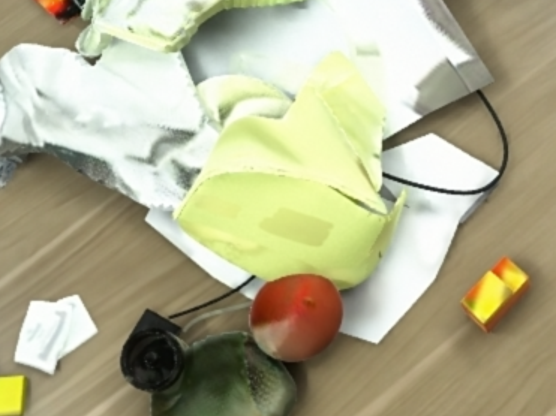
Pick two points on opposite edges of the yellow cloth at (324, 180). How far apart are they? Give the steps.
Physical size ≈ 17.7 cm
Edge pixels: (229, 123), (397, 224)
Size in pixels = √((397 - 229)² + (224 - 123)²) = 196 px
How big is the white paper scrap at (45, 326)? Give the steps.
Physical size ≈ 6.3 cm
Edge pixels: (32, 366), (54, 302)
Size in pixels = √((54 - 32)² + (366 - 302)²) = 68 px
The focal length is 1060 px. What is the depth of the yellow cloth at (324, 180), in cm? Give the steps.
Distance = focal length × physical size / size in pixels = 1060 × 17.7 / 196 = 95.7 cm
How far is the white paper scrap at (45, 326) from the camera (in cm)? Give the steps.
Distance = focal length × physical size / size in pixels = 1060 × 6.3 / 68 = 98.2 cm
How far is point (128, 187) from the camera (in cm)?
104.6
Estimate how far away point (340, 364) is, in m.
0.976
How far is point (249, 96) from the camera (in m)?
1.050
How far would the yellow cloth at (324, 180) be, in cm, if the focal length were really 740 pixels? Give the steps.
Distance = focal length × physical size / size in pixels = 740 × 17.7 / 196 = 66.8 cm
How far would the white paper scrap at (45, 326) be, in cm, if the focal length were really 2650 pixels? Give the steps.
Distance = focal length × physical size / size in pixels = 2650 × 6.3 / 68 = 245.5 cm
